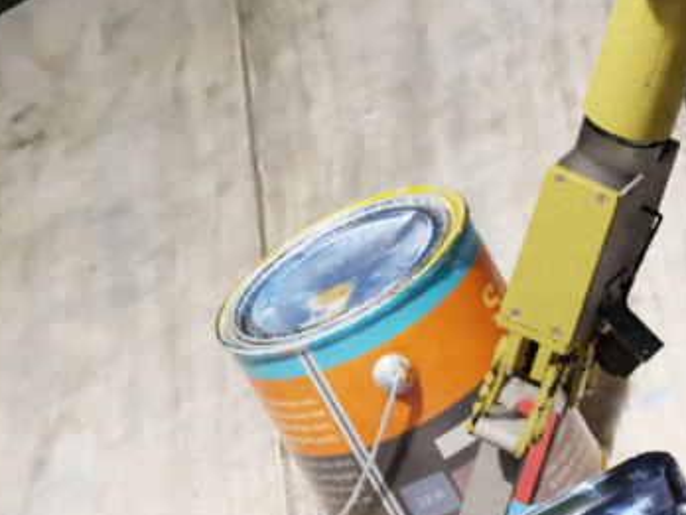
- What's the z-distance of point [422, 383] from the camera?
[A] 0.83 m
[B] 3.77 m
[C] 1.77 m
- B
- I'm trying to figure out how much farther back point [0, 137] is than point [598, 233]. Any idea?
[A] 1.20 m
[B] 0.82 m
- A
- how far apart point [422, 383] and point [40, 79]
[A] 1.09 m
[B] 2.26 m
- A
